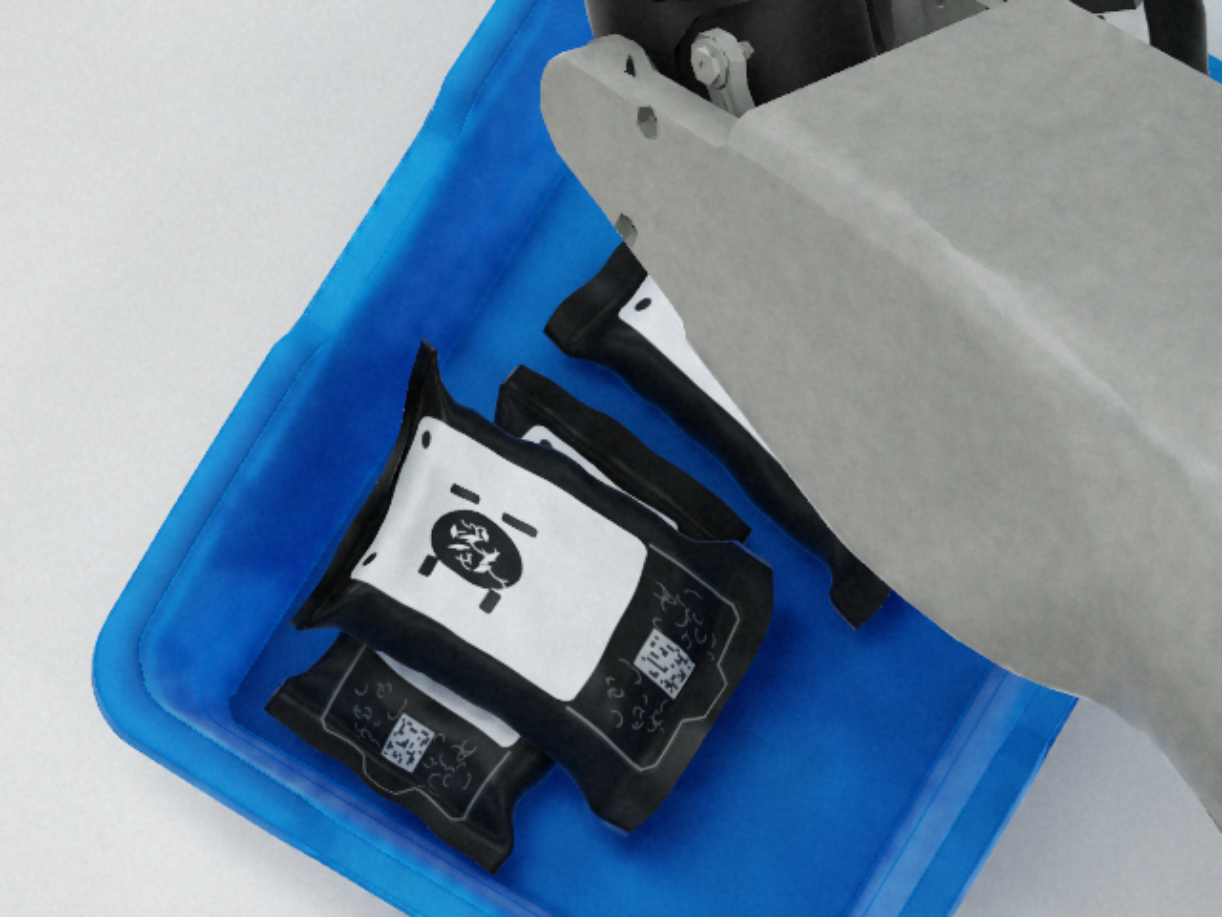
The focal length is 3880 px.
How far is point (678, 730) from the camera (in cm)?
107.8
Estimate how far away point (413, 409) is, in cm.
108.4
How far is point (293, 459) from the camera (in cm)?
109.6
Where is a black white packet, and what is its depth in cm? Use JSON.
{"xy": [472, 574], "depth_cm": 106.9}
